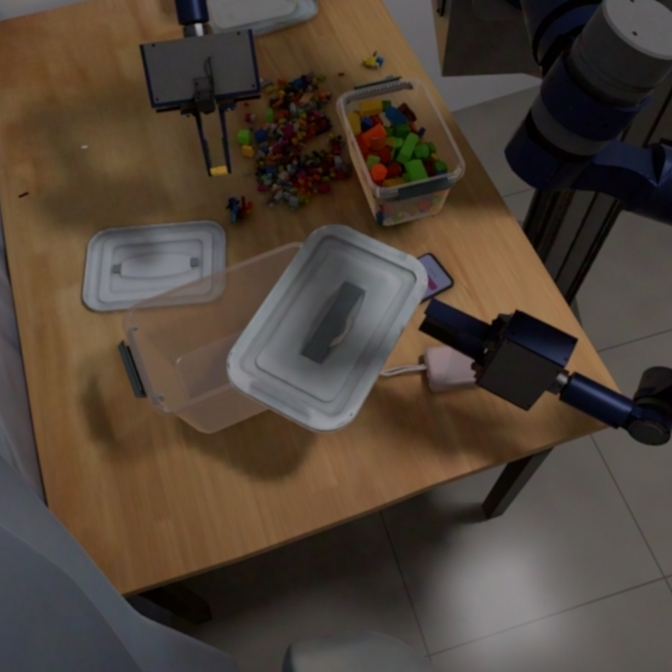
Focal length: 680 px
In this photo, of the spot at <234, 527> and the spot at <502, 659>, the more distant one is the spot at <502, 659>.
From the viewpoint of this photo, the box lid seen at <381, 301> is 99 cm away.
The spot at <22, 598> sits 43 cm from the camera.
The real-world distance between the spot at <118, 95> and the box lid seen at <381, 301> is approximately 83 cm.
